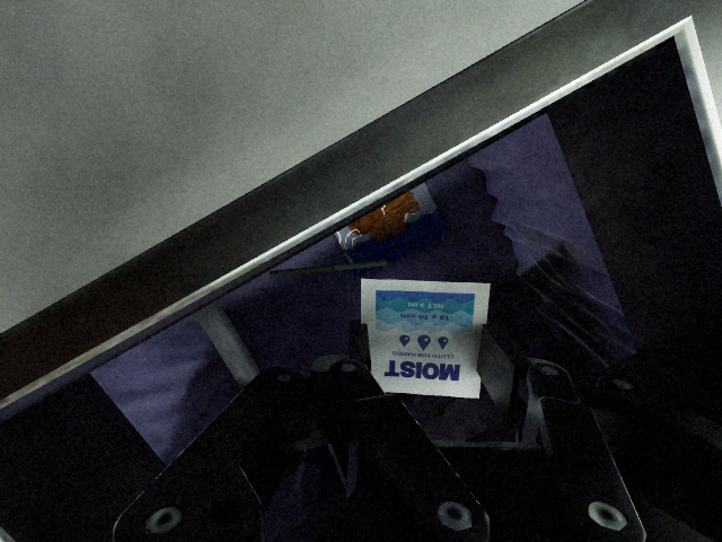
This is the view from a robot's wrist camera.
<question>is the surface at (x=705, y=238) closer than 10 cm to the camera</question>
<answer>No.</answer>
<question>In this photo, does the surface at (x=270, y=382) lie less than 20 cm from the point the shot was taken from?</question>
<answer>Yes.</answer>
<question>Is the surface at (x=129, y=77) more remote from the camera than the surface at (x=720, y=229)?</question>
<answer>No.</answer>
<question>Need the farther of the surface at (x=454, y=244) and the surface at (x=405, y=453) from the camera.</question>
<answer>The surface at (x=454, y=244).</answer>
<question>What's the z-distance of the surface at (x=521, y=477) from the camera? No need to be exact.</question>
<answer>8 cm.</answer>
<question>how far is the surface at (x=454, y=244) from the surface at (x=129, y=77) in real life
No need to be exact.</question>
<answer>44 cm.</answer>
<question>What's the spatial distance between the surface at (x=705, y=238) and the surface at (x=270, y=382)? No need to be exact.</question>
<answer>15 cm.</answer>
